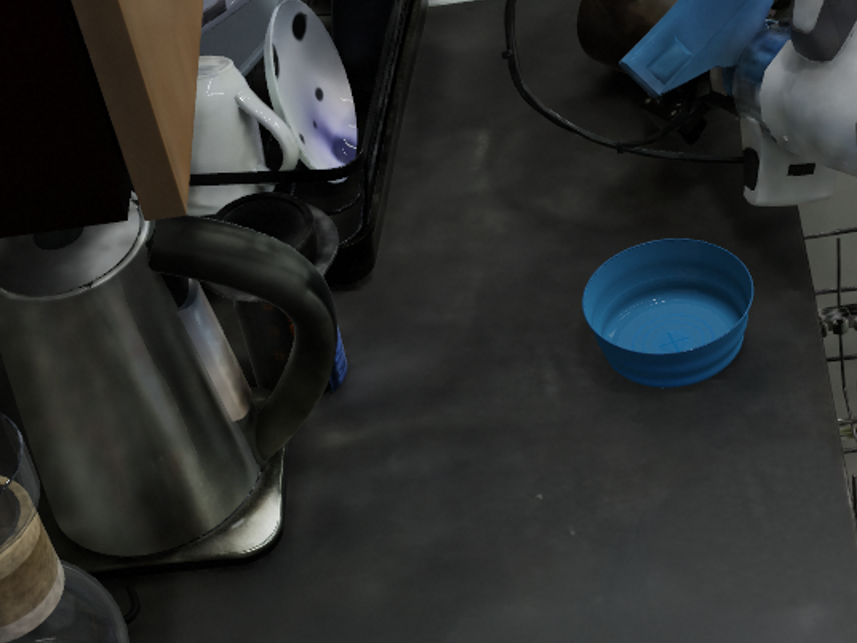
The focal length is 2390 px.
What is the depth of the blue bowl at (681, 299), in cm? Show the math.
True size ≈ 11.6 cm
Edge pixels: (583, 312), (747, 312)
Size in pixels = 747 - 583 = 164 px
Depth = focal length · true size / size in pixels = 2390 · 11.6 / 164 = 169.0 cm
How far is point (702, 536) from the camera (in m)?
1.576
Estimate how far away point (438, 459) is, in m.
1.655
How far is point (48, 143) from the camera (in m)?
1.019
